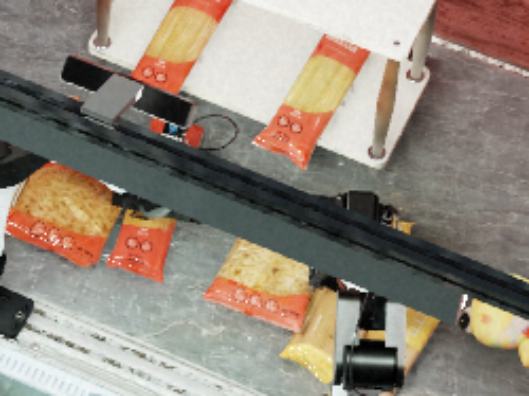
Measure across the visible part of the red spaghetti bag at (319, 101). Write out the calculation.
True span ≈ 7.7 cm
Endpoints: (292, 86), (336, 110)
Apparent span = √((336 - 292)² + (110 - 86)²) = 50 px
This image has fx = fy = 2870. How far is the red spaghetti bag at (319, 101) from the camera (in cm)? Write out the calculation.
Depth = focal length × true span / apparent span = 2870 × 7.7 / 50 = 442.0 cm
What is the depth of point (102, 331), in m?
4.257
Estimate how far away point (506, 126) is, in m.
4.464
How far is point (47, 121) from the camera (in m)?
3.332
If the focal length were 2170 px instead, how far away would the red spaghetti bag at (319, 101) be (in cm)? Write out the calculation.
Depth = focal length × true span / apparent span = 2170 × 7.7 / 50 = 334.2 cm
